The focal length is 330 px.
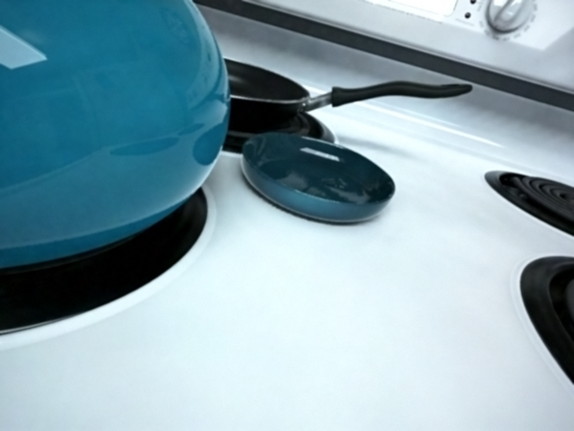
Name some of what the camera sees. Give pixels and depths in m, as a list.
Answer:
- black frying pan [268, 98]: 0.430 m
- dark teal dish [336, 194]: 0.268 m

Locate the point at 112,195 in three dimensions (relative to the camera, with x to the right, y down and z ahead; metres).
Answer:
(-0.059, -0.007, 0.112)

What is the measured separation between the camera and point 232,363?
0.128 meters

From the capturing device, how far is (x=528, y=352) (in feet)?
0.566

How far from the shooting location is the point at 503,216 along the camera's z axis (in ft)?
1.068

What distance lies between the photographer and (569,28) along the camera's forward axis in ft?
1.369

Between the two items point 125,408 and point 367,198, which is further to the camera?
point 367,198

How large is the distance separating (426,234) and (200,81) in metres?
0.200

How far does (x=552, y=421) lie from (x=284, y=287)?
0.419 ft

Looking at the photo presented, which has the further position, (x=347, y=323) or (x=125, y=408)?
(x=347, y=323)

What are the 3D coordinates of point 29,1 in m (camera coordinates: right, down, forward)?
(-0.067, -0.056, 0.087)

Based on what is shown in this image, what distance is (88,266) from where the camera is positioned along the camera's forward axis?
6.44 inches

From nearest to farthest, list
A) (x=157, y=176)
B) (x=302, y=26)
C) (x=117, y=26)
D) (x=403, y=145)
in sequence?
(x=117, y=26) < (x=157, y=176) < (x=403, y=145) < (x=302, y=26)

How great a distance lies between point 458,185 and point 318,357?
30.8 cm

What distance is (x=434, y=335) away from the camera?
0.167 metres

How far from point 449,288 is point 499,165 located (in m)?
0.381

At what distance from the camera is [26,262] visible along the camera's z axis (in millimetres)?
117

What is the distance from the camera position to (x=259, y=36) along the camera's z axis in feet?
1.737
